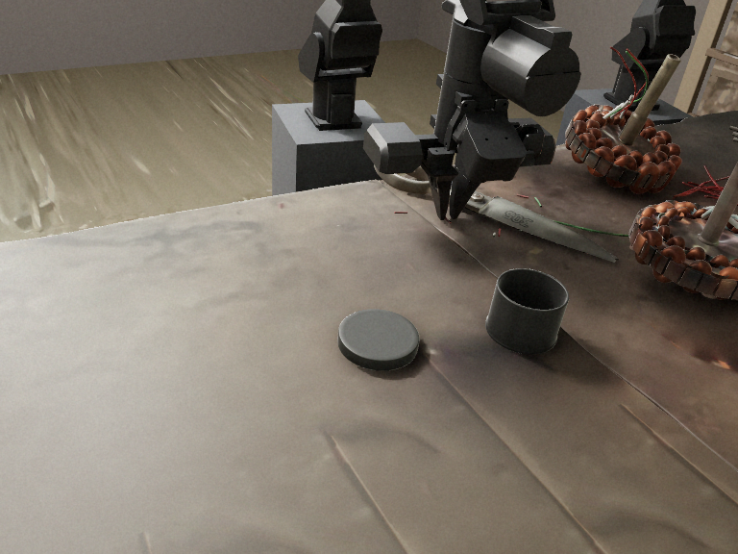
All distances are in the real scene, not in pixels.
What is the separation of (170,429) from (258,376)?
74mm

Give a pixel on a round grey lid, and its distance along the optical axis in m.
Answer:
[364,343], 0.516 m

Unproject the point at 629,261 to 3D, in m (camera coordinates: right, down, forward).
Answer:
(0.263, -0.016, 0.679)

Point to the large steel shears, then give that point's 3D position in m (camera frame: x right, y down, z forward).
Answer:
(572, 238), at (0.210, -0.040, 0.695)

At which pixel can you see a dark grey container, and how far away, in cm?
(534, 294), 57.3 cm

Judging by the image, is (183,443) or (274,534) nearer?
(274,534)

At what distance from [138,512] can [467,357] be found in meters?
0.26

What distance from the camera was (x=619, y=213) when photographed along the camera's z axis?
2.506 feet

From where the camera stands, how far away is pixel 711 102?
1.98m

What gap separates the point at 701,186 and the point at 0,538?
798 mm

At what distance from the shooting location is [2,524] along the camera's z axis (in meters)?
0.38

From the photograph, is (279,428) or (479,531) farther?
(279,428)

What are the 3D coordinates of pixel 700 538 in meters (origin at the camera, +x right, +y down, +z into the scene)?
(0.202, 0.159, 0.411)

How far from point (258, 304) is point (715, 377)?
1.231 ft

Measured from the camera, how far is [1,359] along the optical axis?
1.573 ft

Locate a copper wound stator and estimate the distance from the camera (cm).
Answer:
(629, 154), 78.8 cm

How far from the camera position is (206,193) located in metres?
2.54

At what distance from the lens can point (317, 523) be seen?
0.40 meters

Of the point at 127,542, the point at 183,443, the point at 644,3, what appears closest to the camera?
the point at 127,542

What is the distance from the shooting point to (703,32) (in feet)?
5.99

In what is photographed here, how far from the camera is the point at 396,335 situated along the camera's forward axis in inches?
20.79
